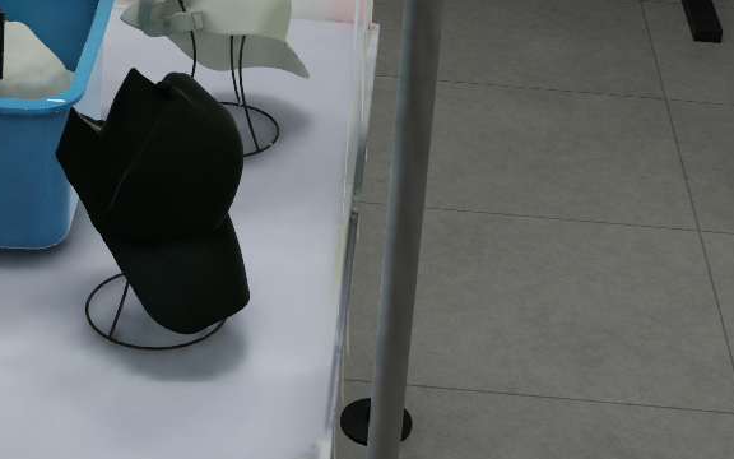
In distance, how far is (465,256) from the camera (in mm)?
2953

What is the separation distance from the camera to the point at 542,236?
303.7 cm

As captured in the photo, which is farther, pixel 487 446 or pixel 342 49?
pixel 487 446

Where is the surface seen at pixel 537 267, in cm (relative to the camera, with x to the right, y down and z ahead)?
(33.3, 7.4, 293.9)

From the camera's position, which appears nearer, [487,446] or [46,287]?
[46,287]

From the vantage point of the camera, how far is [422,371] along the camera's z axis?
262.9 cm

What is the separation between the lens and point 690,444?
250.8 cm

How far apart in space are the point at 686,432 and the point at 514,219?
2.298 ft

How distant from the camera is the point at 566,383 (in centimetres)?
262.8

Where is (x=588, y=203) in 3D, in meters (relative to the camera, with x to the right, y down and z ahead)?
(0.465, -0.055, 3.162)

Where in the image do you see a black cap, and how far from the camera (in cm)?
(176, 163), 131.4 cm

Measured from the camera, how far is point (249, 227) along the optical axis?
1601 millimetres

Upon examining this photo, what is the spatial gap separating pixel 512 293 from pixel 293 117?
1127 millimetres

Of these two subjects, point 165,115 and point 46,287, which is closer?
point 165,115

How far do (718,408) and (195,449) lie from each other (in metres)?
1.510

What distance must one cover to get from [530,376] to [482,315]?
19.3 cm

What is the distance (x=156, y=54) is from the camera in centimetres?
194.4

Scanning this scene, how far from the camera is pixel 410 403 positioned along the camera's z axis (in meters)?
2.551
